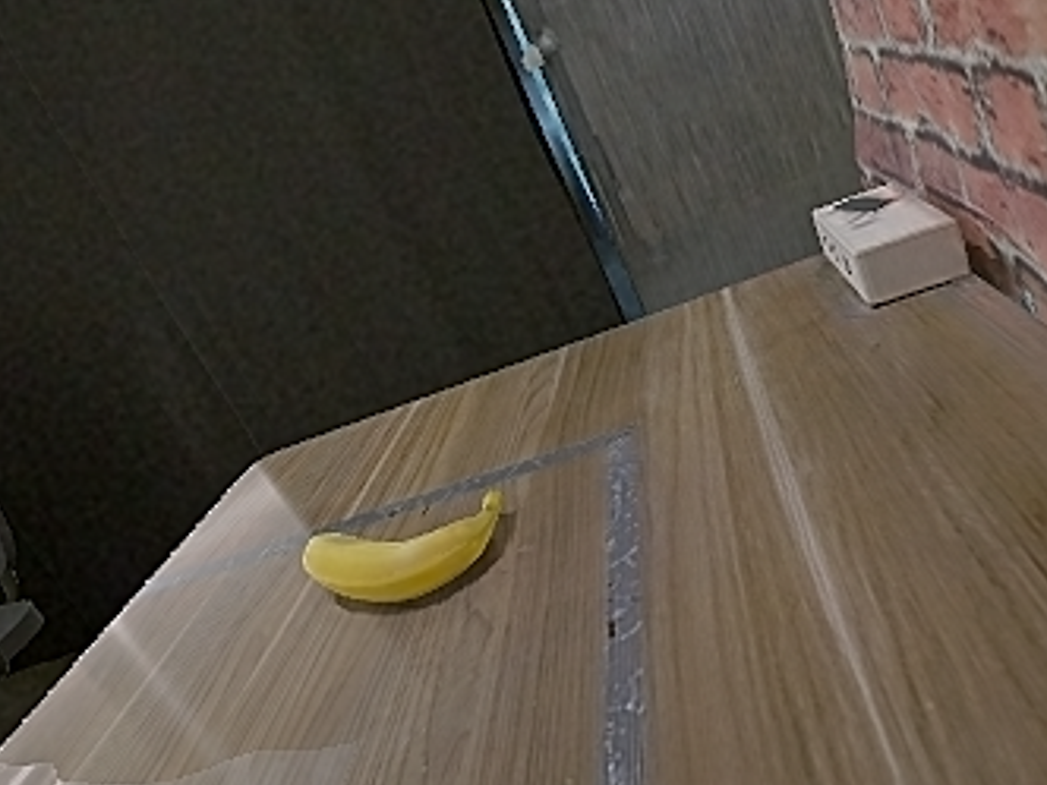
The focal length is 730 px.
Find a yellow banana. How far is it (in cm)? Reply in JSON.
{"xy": [405, 575], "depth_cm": 44.3}
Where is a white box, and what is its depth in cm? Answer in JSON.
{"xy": [875, 247], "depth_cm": 52.6}
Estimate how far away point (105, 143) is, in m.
1.947
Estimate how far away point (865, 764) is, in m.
0.252
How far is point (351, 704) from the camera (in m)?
0.393
